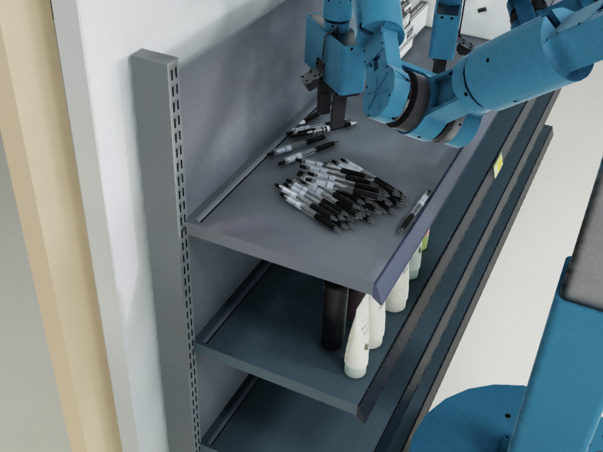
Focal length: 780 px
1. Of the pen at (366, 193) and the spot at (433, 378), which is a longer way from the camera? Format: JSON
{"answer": "spot at (433, 378)"}
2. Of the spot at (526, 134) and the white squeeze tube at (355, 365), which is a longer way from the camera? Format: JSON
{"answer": "spot at (526, 134)"}
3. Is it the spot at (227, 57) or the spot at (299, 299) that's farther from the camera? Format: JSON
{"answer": "spot at (299, 299)"}
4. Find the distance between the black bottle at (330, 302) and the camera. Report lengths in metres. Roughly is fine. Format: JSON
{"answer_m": 1.3}
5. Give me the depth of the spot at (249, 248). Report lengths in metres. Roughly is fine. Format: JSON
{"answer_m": 1.2}
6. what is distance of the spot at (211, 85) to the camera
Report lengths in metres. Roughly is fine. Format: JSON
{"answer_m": 1.2}
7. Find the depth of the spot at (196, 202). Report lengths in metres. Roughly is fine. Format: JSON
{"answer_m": 1.3}
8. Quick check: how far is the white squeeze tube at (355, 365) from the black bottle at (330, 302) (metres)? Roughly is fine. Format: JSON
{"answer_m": 0.1}
